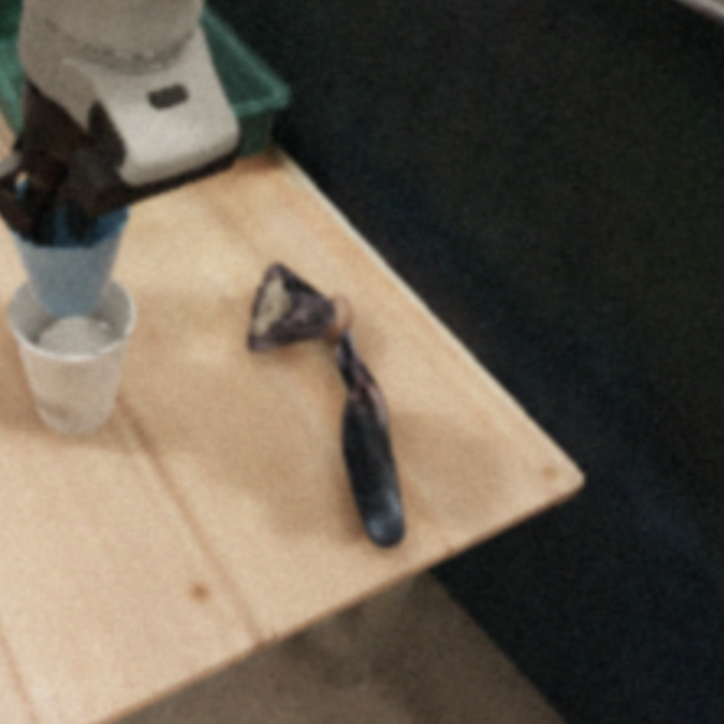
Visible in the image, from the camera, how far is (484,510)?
771mm

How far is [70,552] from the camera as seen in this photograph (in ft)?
2.211

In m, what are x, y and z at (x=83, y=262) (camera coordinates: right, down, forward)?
(-0.175, -0.062, 0.590)

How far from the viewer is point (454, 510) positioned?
0.765 m

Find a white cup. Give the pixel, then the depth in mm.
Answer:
(86, 396), 691 mm

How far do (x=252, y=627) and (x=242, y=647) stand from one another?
1.5 centimetres

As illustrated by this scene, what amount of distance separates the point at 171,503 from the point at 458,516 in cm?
21.5

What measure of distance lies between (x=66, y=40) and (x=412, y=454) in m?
0.460

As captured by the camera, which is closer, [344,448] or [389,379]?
[344,448]

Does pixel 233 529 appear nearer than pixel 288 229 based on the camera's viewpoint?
Yes

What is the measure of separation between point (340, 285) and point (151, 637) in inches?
14.89

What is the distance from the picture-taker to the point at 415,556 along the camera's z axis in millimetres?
732

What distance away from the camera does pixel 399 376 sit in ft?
2.764

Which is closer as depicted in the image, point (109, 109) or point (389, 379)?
point (109, 109)

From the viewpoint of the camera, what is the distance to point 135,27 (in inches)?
16.70

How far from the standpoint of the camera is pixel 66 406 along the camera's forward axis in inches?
27.43

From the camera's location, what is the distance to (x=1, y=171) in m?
0.518

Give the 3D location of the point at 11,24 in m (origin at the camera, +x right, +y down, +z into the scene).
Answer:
(-0.405, -0.393, 1.050)
